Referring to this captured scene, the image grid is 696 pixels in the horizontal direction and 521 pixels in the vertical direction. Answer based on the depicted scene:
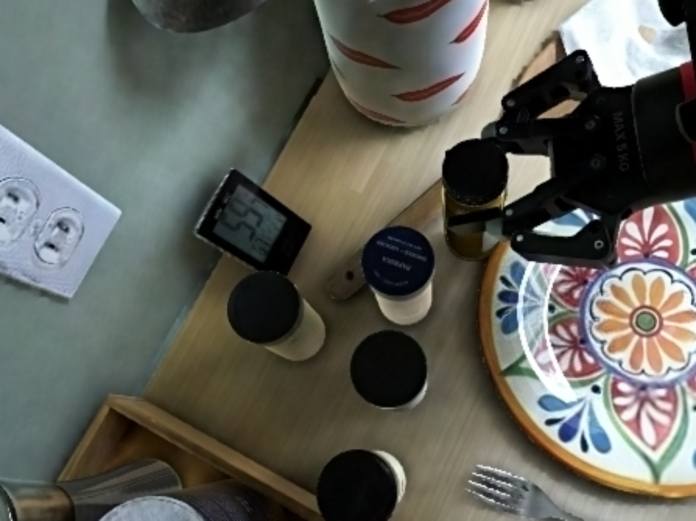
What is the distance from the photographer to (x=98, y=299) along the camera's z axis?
399 millimetres

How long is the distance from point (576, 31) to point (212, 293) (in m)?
0.40

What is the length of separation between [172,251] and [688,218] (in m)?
0.42

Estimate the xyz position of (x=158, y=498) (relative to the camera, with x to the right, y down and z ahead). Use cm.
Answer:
(-10.5, 13.3, 31.0)

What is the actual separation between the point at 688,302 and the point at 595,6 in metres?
0.28

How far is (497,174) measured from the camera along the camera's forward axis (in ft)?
1.17

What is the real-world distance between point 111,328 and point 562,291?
0.35 metres

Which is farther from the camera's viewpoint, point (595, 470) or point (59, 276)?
point (595, 470)

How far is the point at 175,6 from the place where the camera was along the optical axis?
29.4 cm

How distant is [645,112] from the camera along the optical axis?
295mm

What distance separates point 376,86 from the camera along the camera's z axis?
46.7 cm

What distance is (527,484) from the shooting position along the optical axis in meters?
0.41

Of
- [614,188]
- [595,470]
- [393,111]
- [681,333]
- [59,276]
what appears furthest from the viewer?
[393,111]

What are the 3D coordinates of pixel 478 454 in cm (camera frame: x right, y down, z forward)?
(10.4, 15.4, 42.8)

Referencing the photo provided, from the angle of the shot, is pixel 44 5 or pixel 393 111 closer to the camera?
pixel 44 5

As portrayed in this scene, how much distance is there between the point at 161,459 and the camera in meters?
0.46

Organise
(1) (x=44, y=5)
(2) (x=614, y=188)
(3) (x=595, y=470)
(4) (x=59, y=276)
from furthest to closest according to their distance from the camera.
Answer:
(3) (x=595, y=470) > (4) (x=59, y=276) > (2) (x=614, y=188) > (1) (x=44, y=5)

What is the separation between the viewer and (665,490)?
38.4cm

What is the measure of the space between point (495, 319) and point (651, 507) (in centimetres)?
18.3

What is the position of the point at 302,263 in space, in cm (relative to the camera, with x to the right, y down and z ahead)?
(-3.9, 0.4, 49.9)

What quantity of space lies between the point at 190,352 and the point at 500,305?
266 millimetres

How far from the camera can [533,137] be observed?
1.162ft

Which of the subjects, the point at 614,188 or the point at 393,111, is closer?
the point at 614,188
